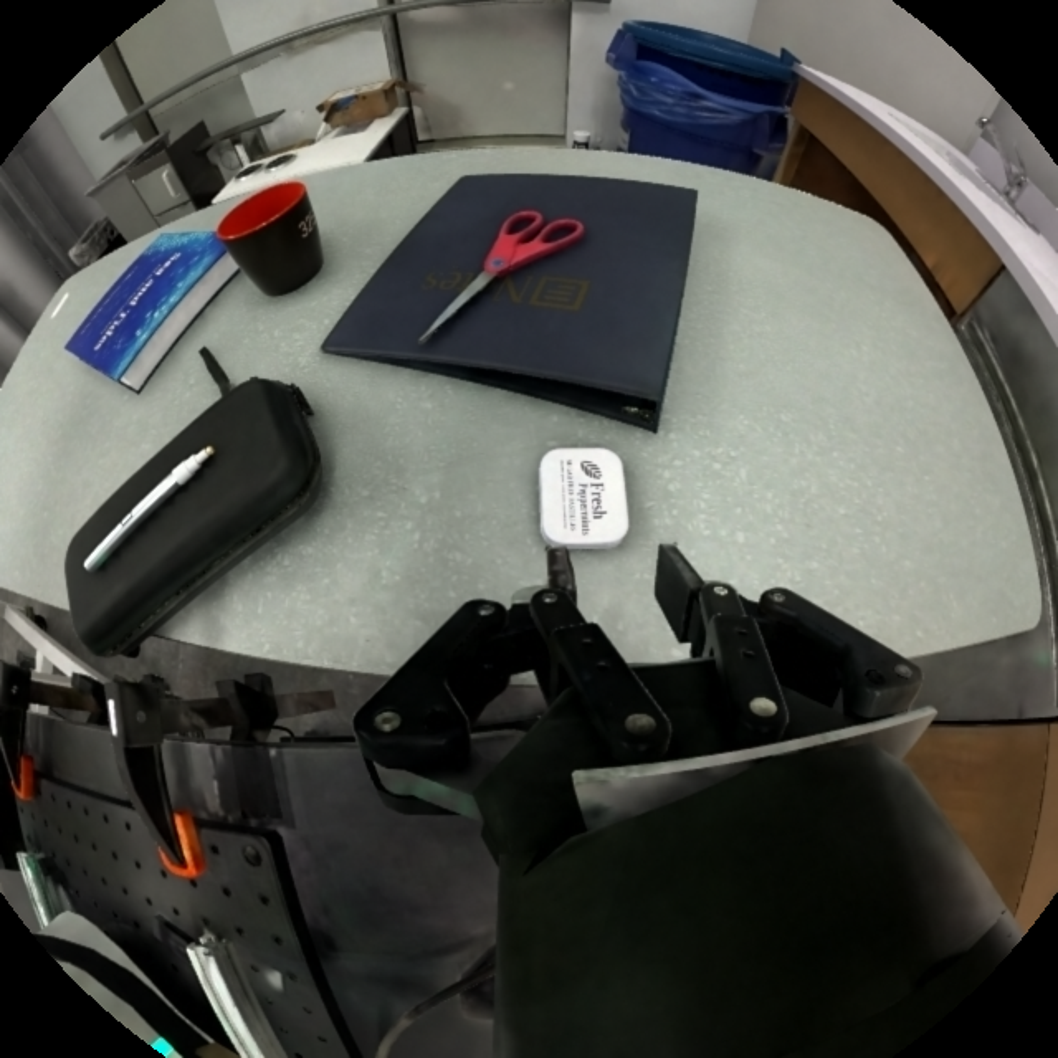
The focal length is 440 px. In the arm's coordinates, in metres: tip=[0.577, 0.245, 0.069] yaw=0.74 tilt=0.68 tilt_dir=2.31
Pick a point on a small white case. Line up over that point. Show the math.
Small white case: at (577, 498)
Going straight down, the gripper lands at: (588, 599)
Error right in the picture ≈ -0.005 m
Error up in the picture ≈ 0.055 m
Picture right, in the arm's axes = (cos(yaw), sin(yaw)) = (cos(0.74), sin(0.74)) = (0.738, 0.674)
Picture up, in the arm's axes = (-sin(yaw), cos(yaw)) = (-0.674, 0.738)
Move = error right × picture right + error up × picture up = -0.005 × (0.738, 0.674) + 0.055 × (-0.674, 0.738) = (-0.041, 0.037) m
New position = tip + move = (0.577, 0.245) + (-0.041, 0.037) = (0.536, 0.282) m
Distance to move = √((-0.041)² + 0.037²) = 0.055 m
Already lined up (within 0.02 m)? 0.055 ≥ 0.02, so no
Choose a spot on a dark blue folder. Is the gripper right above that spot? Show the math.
Dark blue folder: at (619, 329)
Going straight down, the gripper lands at: (588, 599)
Error right in the picture ≈ 0.029 m
Error up in the picture ≈ 0.167 m
Picture right, in the arm's axes = (cos(yaw), sin(yaw)) = (cos(0.74), sin(0.74)) = (0.738, 0.674)
Picture up, in the arm's axes = (-sin(yaw), cos(yaw)) = (-0.674, 0.738)
Move = error right × picture right + error up × picture up = 0.029 × (0.738, 0.674) + 0.167 × (-0.674, 0.738) = (-0.091, 0.143) m
New position = tip + move = (0.577, 0.245) + (-0.091, 0.143) = (0.486, 0.388) m
Distance to move = √((-0.091)² + 0.143²) = 0.169 m
Lined up (within 0.02 m)? 0.169 ≥ 0.02, so no
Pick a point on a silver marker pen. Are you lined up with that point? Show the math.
Silver marker pen: at (179, 473)
Going straight down, the gripper lands at: (588, 599)
Error right in the picture ≈ -0.237 m
Error up in the picture ≈ 0.059 m
Picture right, in the arm's axes = (cos(yaw), sin(yaw)) = (cos(0.74), sin(0.74)) = (0.738, 0.674)
Picture up, in the arm's axes = (-sin(yaw), cos(yaw)) = (-0.674, 0.738)
Move = error right × picture right + error up × picture up = -0.237 × (0.738, 0.674) + 0.059 × (-0.674, 0.738) = (-0.215, -0.116) m
New position = tip + move = (0.577, 0.245) + (-0.215, -0.116) = (0.362, 0.129) m
Distance to move = √((-0.215)² + (-0.116)²) = 0.244 m
Lined up (within 0.02 m)? 0.244 ≥ 0.02, so no
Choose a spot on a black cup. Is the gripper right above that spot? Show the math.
Black cup: at (262, 243)
Going straight down, the gripper lands at: (588, 599)
Error right in the picture ≈ -0.248 m
Error up in the picture ≈ 0.273 m
Picture right, in the arm's axes = (cos(yaw), sin(yaw)) = (cos(0.74), sin(0.74)) = (0.738, 0.674)
Picture up, in the arm's axes = (-sin(yaw), cos(yaw)) = (-0.674, 0.738)
Move = error right × picture right + error up × picture up = -0.248 × (0.738, 0.674) + 0.273 × (-0.674, 0.738) = (-0.367, 0.034) m
New position = tip + move = (0.577, 0.245) + (-0.367, 0.034) = (0.210, 0.279) m
Distance to move = √((-0.367)² + 0.034²) = 0.369 m
Lined up (within 0.02 m)? 0.369 ≥ 0.02, so no
